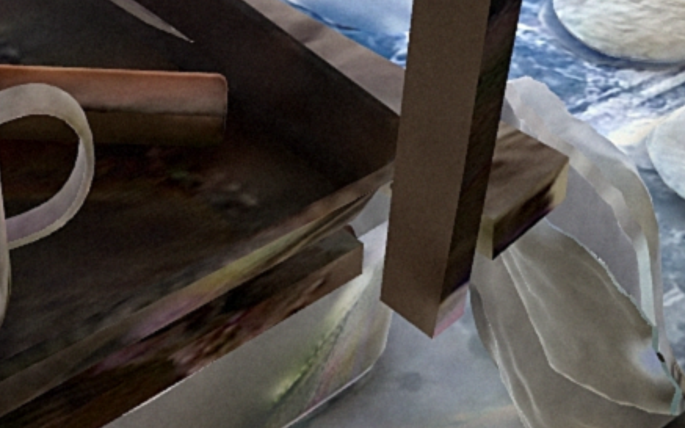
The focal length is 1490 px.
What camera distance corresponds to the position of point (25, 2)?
608 mm

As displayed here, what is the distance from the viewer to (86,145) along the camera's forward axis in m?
0.45

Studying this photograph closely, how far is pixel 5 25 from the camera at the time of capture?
1.951ft

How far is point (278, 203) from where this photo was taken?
1.710ft

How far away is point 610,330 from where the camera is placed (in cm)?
60.3

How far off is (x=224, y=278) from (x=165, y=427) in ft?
0.77

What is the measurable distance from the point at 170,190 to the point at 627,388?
22.8cm

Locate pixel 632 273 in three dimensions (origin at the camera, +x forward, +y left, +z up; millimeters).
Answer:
(646, -123, -26)

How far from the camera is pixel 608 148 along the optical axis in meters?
0.65

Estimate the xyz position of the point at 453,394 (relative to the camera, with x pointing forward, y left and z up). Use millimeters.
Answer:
(817, -61, -99)

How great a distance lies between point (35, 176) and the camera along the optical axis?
52.6 centimetres

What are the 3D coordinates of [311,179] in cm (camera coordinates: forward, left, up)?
(53.2, 1.1, 1.2)

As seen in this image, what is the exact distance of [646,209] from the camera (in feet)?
2.09

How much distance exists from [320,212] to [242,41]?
0.11m

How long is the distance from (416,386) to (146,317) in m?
0.38

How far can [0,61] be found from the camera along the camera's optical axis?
0.58m
